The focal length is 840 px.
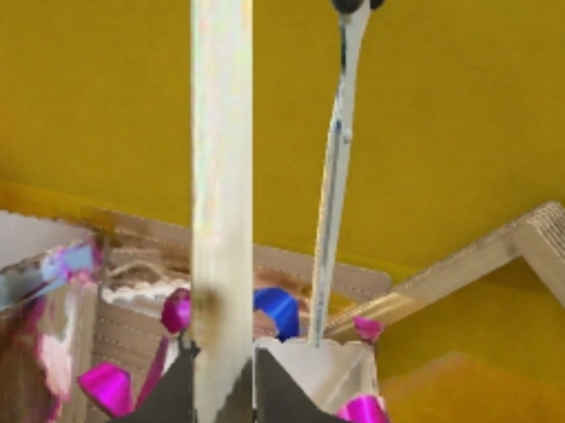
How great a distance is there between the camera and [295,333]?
0.338m

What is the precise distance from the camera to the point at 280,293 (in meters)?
0.339

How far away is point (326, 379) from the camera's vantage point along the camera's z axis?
31.4 centimetres

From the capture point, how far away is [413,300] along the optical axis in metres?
0.324

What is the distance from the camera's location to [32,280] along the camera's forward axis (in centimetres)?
40.5

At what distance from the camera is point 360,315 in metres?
0.334

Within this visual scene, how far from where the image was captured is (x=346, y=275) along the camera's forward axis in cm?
38.8

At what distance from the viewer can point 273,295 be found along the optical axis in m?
0.341
